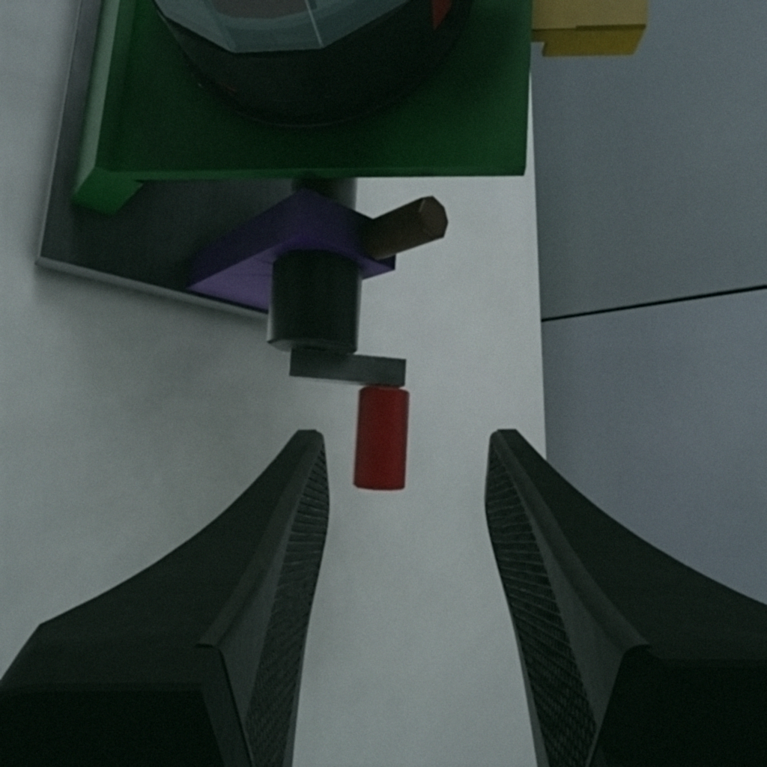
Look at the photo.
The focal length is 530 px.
Measured at the fingertips, my distance to the stand at 189,231 is 5.8 inches.
Measured left/right from the fingertips, the spot at 432,449 sits 0.9 inches right.
In the gripper's frame, the spot at 429,202's up/down displacement from the approach line is 2.0 inches up.
